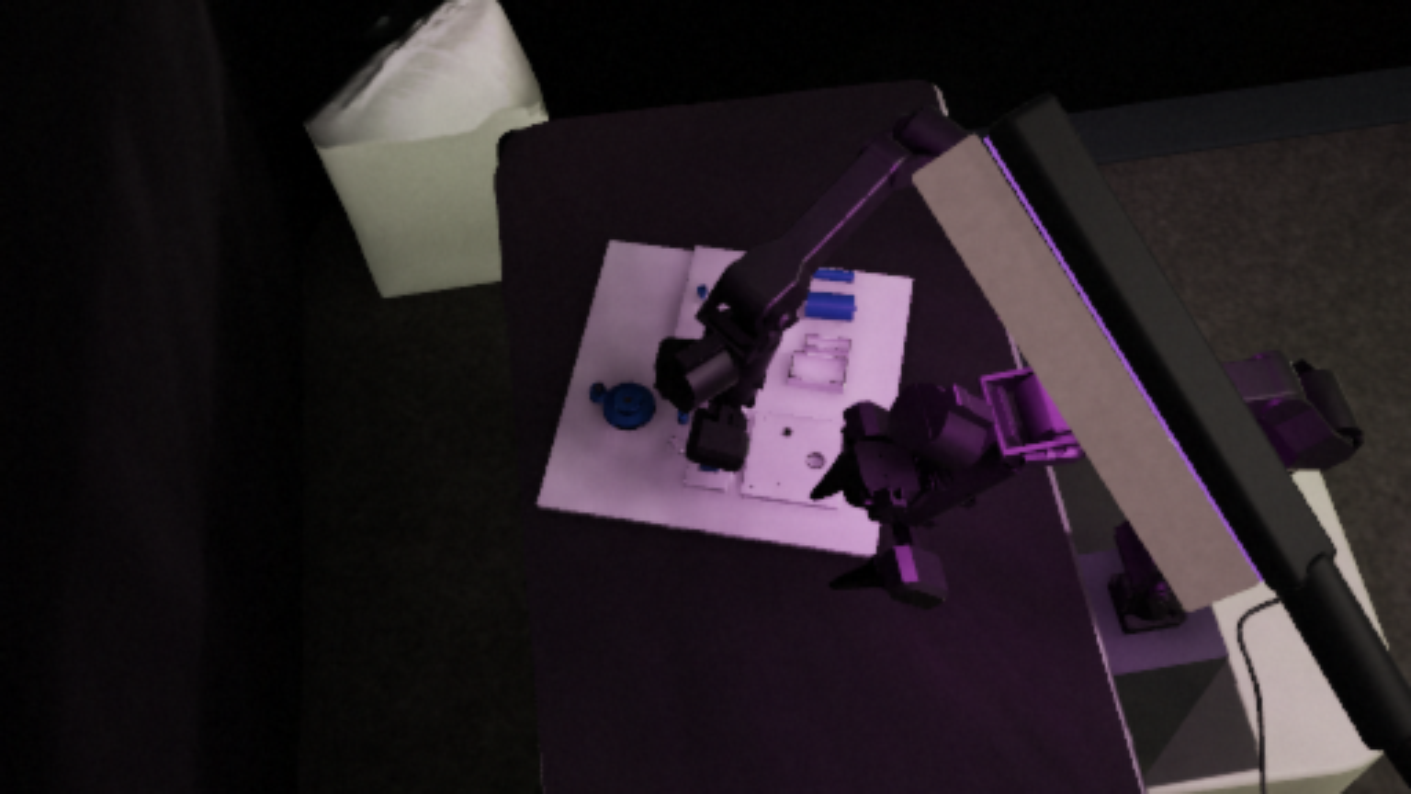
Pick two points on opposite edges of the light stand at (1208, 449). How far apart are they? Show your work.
Real size ~ 10.7 cm
Opposite edges: (1119, 505), (1256, 419)
Size in pixels = sqrt((1256 - 1119)**2 + (505 - 419)**2) = 162 px
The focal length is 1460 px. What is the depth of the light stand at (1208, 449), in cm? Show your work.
Distance = focal length * real size / size in pixels = 1460 * 10.7 / 162 = 96.4 cm
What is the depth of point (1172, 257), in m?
2.866
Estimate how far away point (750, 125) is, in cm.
195.4
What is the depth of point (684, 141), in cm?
194.3
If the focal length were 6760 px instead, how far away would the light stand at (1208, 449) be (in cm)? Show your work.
Distance = focal length * real size / size in pixels = 6760 * 10.7 / 162 = 446.5 cm
